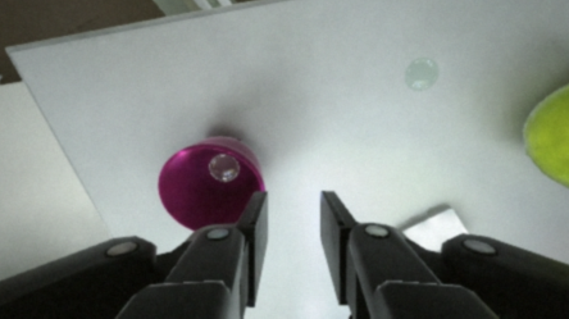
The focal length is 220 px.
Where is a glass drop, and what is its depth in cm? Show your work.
Position in the image: (426, 76)
Edges: (421, 57), (421, 90)
Apparent size = 90 - 57 = 33 px
Physical size ≈ 1.9 cm
Depth = focal length · physical size / apparent size = 220 · 1.9 / 33 = 12.7 cm
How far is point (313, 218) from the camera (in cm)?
17.1
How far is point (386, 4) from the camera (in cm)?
12.2
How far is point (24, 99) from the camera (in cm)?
35.0
